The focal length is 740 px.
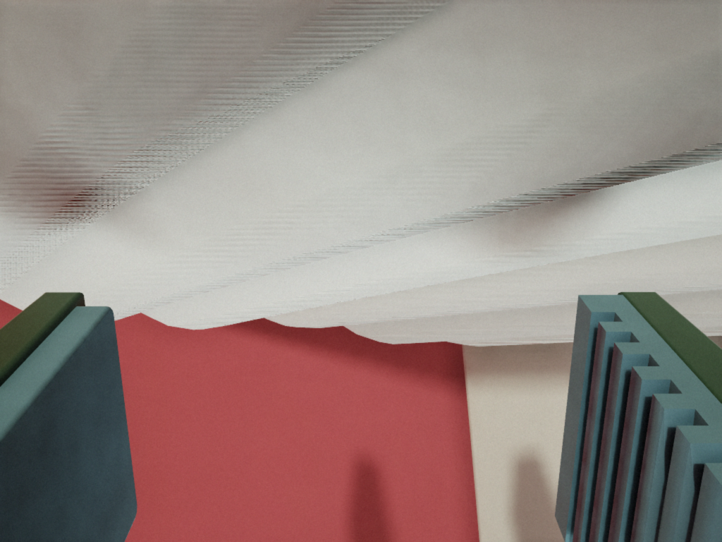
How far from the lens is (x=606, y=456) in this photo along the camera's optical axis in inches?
2.32

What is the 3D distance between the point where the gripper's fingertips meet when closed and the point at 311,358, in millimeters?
179

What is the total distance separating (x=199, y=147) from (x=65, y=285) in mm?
81

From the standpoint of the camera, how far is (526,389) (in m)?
0.24

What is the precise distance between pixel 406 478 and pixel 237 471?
6.4 cm

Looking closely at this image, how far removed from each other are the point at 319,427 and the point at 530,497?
0.232 ft

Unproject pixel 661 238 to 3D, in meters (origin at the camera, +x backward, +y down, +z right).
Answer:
(-0.080, -0.004, 0.033)

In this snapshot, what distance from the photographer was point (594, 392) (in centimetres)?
6.2

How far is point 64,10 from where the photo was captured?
3.8cm

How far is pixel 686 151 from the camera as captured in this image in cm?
4.7

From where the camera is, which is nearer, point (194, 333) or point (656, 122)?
point (656, 122)

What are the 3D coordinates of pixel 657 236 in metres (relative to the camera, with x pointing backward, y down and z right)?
(-0.080, -0.004, 0.032)

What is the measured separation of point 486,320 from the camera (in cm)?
17.8

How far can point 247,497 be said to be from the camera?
223 mm

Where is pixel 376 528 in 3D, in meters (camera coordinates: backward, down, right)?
(-0.245, 0.086, 0.005)

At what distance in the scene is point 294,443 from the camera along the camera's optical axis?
23.7 centimetres

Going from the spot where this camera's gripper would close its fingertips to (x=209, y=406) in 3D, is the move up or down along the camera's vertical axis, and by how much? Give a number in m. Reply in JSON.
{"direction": "down", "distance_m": 0.027}

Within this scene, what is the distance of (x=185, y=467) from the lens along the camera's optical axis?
8.48 inches

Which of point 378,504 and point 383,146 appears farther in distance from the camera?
point 378,504

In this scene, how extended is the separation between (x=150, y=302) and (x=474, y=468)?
15.7 centimetres

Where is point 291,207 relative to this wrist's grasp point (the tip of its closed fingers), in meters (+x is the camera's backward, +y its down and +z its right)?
(-0.001, -0.020, -0.006)

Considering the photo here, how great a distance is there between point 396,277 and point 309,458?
0.14 meters

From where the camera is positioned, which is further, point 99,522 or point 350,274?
point 350,274

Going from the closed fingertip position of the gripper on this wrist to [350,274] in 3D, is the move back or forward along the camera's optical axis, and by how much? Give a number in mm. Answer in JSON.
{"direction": "forward", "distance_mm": 46}

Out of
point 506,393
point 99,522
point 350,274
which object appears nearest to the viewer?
point 99,522

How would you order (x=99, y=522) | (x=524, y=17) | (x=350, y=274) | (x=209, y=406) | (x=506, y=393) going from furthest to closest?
(x=506, y=393) > (x=209, y=406) > (x=350, y=274) > (x=99, y=522) > (x=524, y=17)

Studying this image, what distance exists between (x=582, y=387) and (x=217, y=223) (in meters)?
0.04
